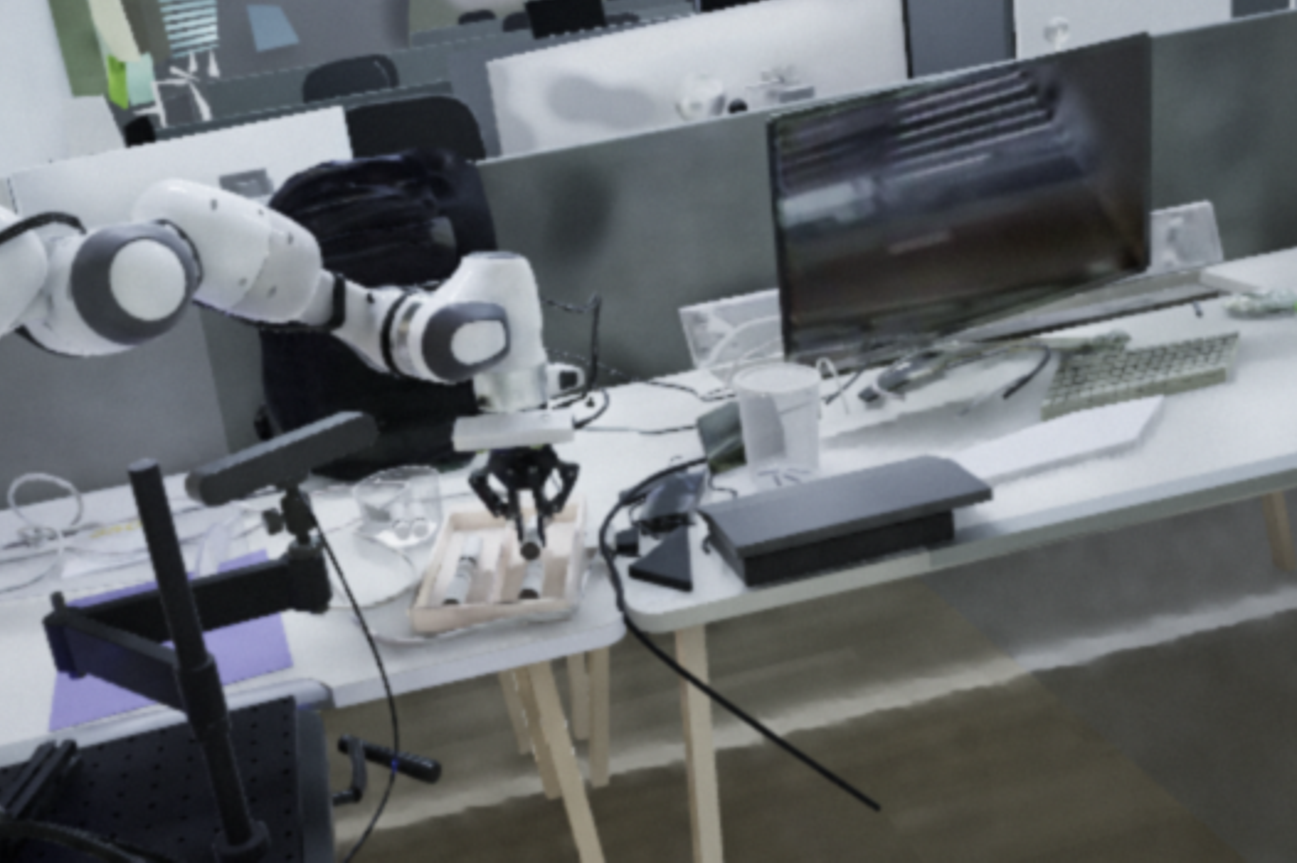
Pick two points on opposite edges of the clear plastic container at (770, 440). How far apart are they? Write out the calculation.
True size ~ 9.1 cm
Edge pixels: (745, 441), (818, 437)
Size in pixels = sqrt((818 - 745)**2 + (441 - 437)**2) = 73 px
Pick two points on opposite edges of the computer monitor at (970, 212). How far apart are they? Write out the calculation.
True size ~ 36.3 cm
Edge pixels: (940, 77), (995, 320)
Size in pixels = sqrt((995 - 940)**2 + (320 - 77)**2) = 249 px
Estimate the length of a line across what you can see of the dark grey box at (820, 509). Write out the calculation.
True size ~ 31.0 cm
Edge pixels: (715, 533), (973, 475)
Size in pixels = sqrt((973 - 715)**2 + (533 - 475)**2) = 264 px
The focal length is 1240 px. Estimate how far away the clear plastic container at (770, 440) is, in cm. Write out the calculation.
Distance from the camera = focal length * true size / size in pixels = 1240 * 9.1 / 73 = 154.6 cm
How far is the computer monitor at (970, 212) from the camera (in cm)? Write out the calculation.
Distance from the camera = focal length * true size / size in pixels = 1240 * 36.3 / 249 = 180.8 cm
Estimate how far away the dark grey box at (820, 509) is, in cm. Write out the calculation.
Distance from the camera = focal length * true size / size in pixels = 1240 * 31.0 / 264 = 145.6 cm
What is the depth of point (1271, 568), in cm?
256.3
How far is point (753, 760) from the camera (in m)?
2.225
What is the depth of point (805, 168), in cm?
161.4
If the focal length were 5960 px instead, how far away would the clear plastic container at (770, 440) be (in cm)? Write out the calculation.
Distance from the camera = focal length * true size / size in pixels = 5960 * 9.1 / 73 = 743.0 cm
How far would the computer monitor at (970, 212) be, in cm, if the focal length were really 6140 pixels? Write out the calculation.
Distance from the camera = focal length * true size / size in pixels = 6140 * 36.3 / 249 = 895.1 cm
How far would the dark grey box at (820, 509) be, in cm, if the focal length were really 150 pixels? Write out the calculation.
Distance from the camera = focal length * true size / size in pixels = 150 * 31.0 / 264 = 17.6 cm
